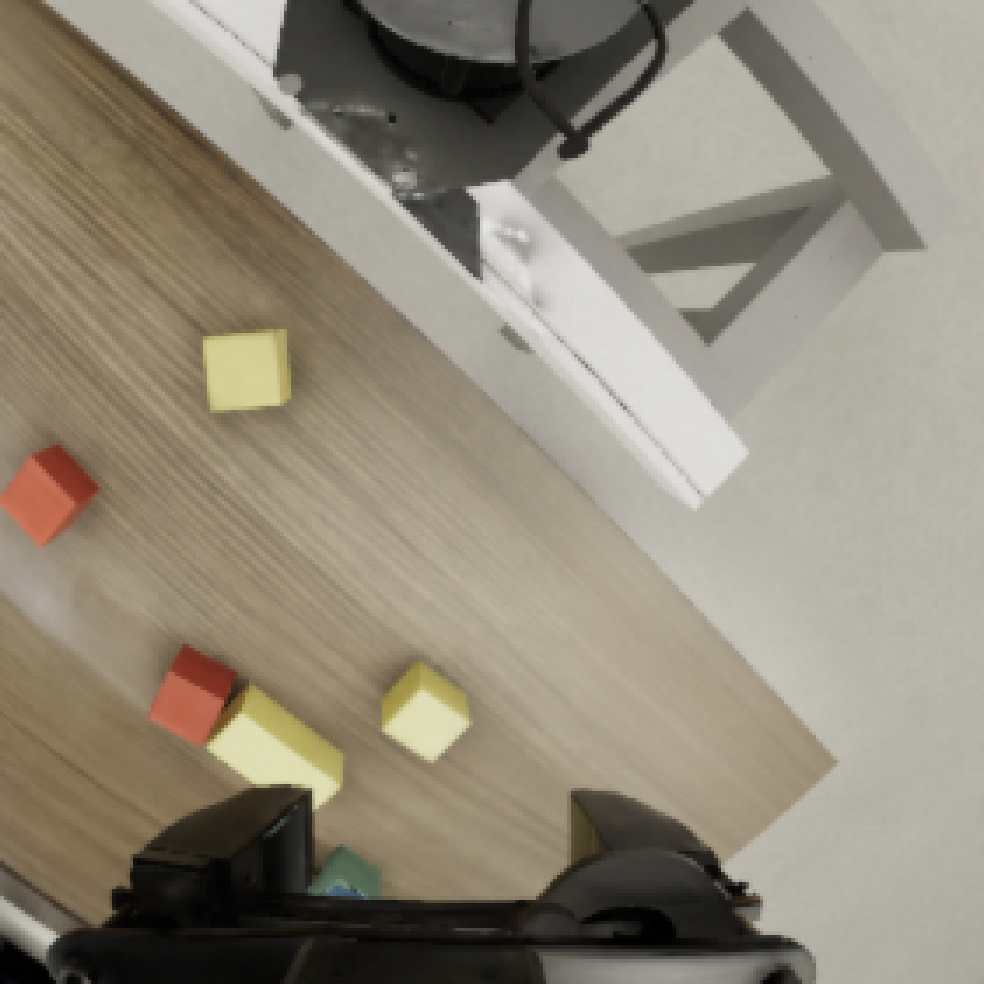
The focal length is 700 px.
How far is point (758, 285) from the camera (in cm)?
34.8
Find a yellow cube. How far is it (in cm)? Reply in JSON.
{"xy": [432, 712], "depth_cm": 29.7}
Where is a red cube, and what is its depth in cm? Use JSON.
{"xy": [180, 691], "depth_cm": 28.3}
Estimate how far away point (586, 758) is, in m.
0.34
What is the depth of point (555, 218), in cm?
31.9
